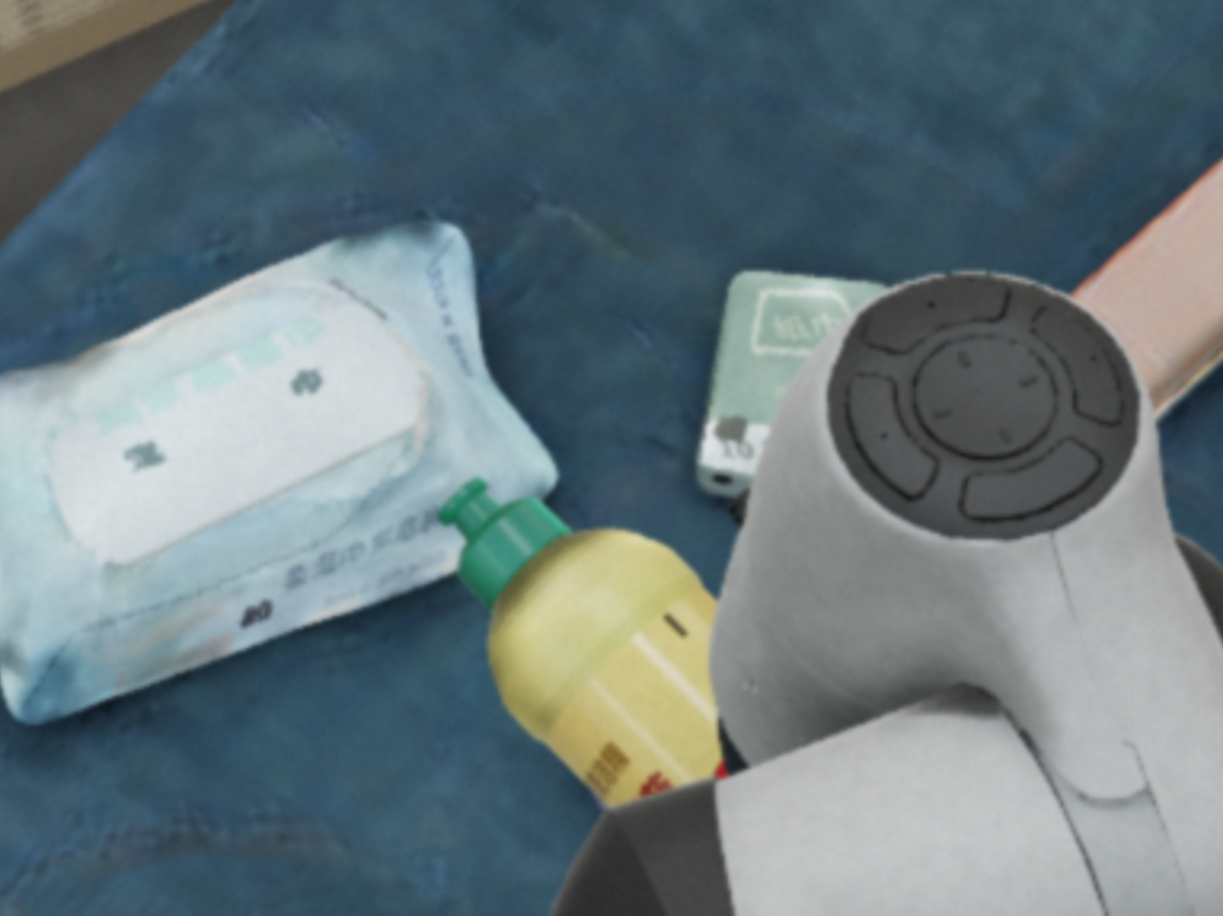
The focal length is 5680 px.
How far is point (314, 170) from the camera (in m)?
1.89
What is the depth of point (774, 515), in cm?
128.0
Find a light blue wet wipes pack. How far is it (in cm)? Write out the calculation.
Position in the image: (132, 572)
Endpoints: (175, 313), (298, 628)
Size in the image = √((298 - 175)² + (628 - 313)²) = 338 px
True size ≈ 10.8 cm
Distance from the camera = focal length × true size / size in the image = 5680 × 10.8 / 338 = 181.5 cm
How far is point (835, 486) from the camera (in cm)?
124.2
